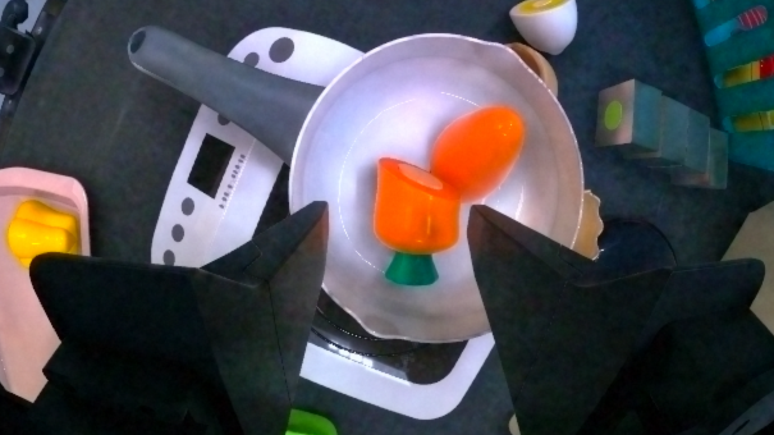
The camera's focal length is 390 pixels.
Q: My camera shows the spot at (236, 94); should I move up or down in this frame to point straight at it?
a) down
b) up
A: b
Q: Is the spot at (236, 94) leftwards compared to the claw?
a) No
b) Yes
A: b
Q: Is the spot at (397, 406) at a distance of less than 2 inches from the tips of the gripper fingers?
a) Yes
b) No
A: b
